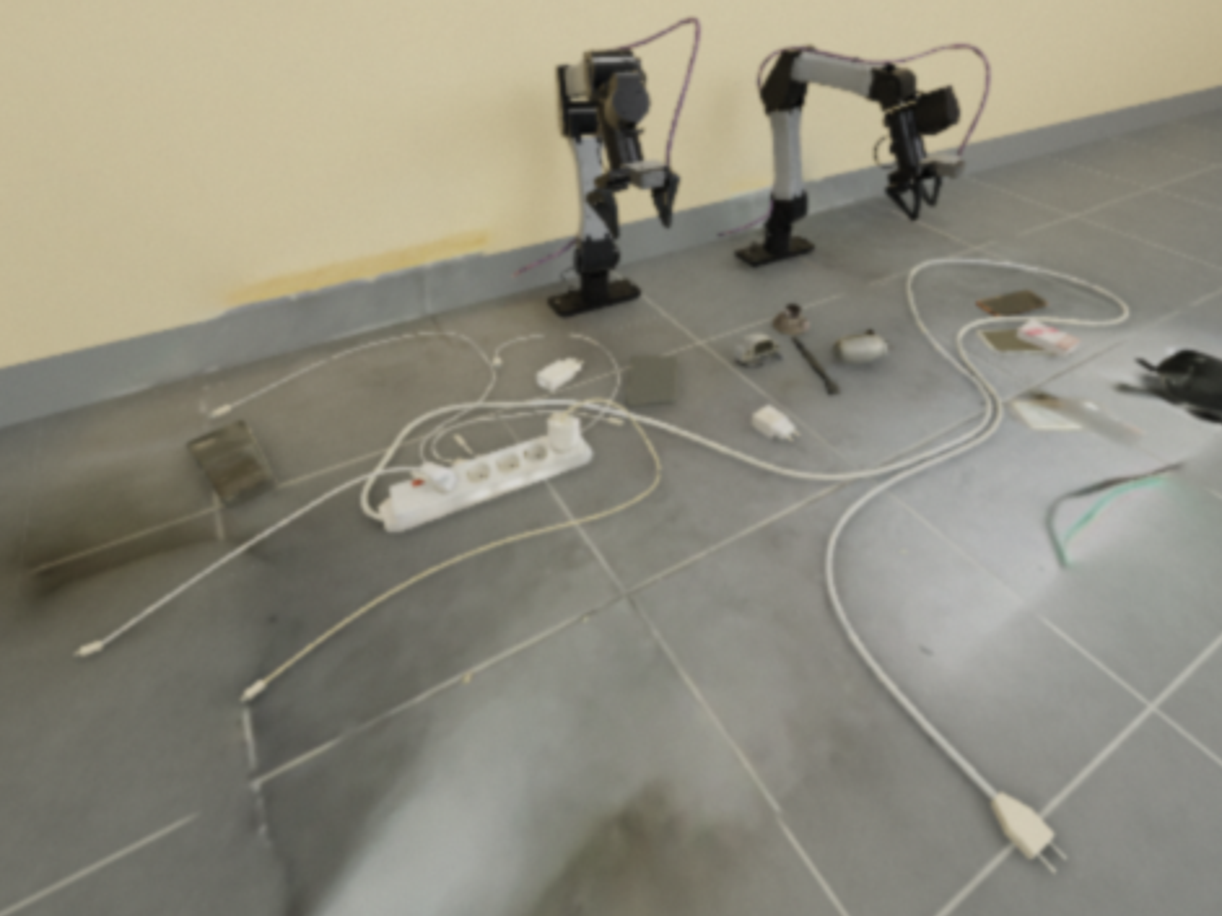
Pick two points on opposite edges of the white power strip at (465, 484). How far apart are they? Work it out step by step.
Actual size: about 31.5 cm
Edges: (380, 513), (586, 445)
Apparent size = sqrt((586 - 380)^2 + (513 - 445)^2) = 217 px
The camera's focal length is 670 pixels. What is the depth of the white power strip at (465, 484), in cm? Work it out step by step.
Depth = focal length * actual size / apparent size = 670 * 31.5 / 217 = 97.3 cm
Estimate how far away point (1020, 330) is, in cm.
138.3
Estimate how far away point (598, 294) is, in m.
1.43
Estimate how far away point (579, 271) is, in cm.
139.4
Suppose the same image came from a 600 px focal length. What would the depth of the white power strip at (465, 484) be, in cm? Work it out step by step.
Depth = focal length * actual size / apparent size = 600 * 31.5 / 217 = 87.1 cm
